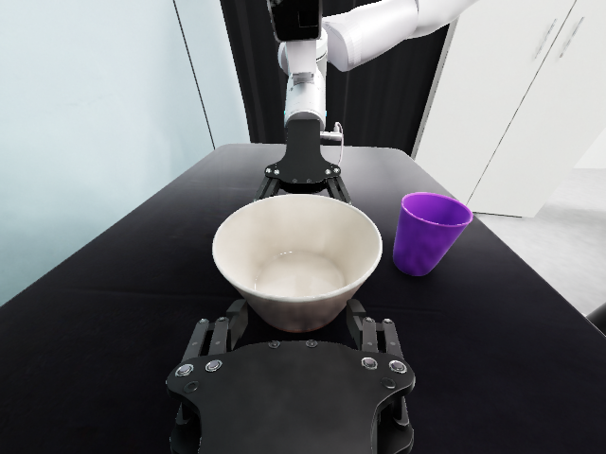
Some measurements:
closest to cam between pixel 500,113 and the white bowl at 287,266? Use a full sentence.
In the comparison between pixel 500,113 and the white bowl at 287,266, the closer to the camera is the white bowl at 287,266.

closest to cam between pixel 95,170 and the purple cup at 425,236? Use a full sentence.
In the comparison between pixel 95,170 and the purple cup at 425,236, the closer to the camera is the purple cup at 425,236.

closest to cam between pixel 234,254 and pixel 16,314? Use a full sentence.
In the comparison between pixel 234,254 and pixel 16,314, the closer to the camera is pixel 234,254.

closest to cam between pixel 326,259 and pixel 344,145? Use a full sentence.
In the comparison between pixel 326,259 and pixel 344,145, the closer to the camera is pixel 326,259.

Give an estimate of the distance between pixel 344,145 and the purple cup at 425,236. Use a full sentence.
Measured in 3D, the distance from pixel 344,145 to the purple cup at 425,236 is 60.8 inches.

